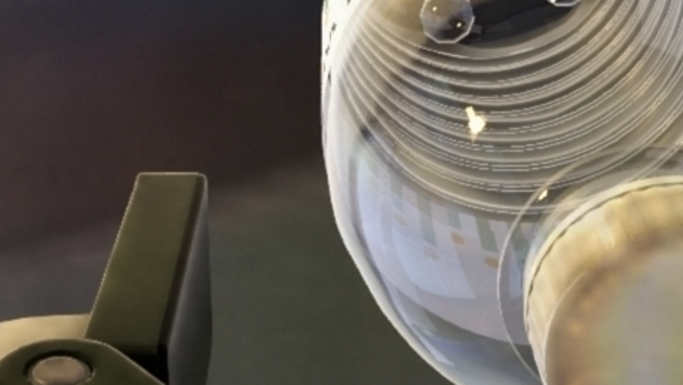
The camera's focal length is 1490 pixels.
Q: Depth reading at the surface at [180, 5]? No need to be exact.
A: 0.33m
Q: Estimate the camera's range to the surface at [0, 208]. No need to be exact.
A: 0.35m
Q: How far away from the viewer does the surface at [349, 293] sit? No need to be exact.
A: 0.36m
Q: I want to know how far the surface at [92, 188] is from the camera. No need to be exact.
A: 0.34m
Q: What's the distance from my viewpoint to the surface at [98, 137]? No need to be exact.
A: 0.34m
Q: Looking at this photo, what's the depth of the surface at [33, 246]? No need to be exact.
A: 0.35m
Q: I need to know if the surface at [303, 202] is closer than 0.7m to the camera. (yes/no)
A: yes
